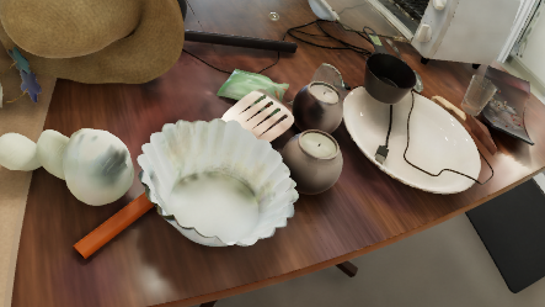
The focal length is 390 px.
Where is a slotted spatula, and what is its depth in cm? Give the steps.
Position in the image: (246, 123)
Edge pixels: (240, 100), (277, 136)
Span in the image = sqrt((277 - 240)^2 + (136 - 100)^2) = 52 px
True span: about 6.7 cm
Depth = focal length * true span / span in the image = 390 * 6.7 / 52 = 50.2 cm
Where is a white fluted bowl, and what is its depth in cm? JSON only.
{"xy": [218, 159], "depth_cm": 42.1}
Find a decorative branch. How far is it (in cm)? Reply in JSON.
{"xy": [30, 83], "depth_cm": 41.7}
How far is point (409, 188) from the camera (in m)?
0.464
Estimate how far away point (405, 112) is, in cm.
58.7
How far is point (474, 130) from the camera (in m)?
0.590
